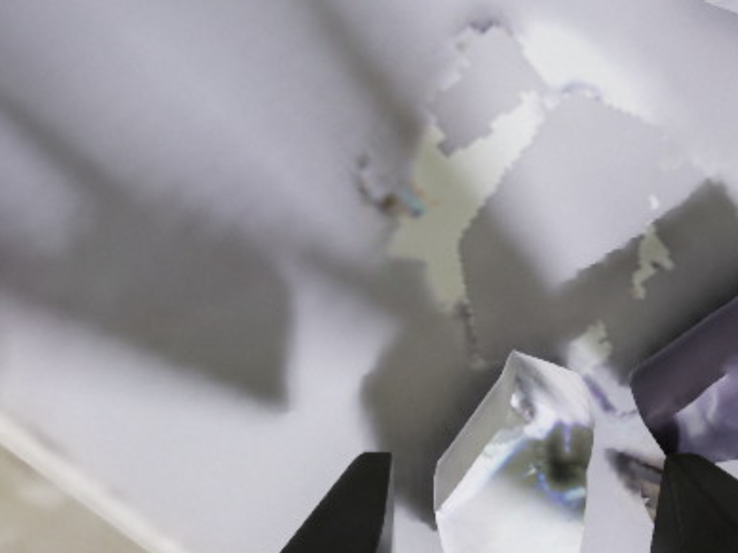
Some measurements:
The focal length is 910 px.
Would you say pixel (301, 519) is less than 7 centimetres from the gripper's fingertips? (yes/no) yes
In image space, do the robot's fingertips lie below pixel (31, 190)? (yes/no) yes
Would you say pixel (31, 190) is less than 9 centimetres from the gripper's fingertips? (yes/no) yes
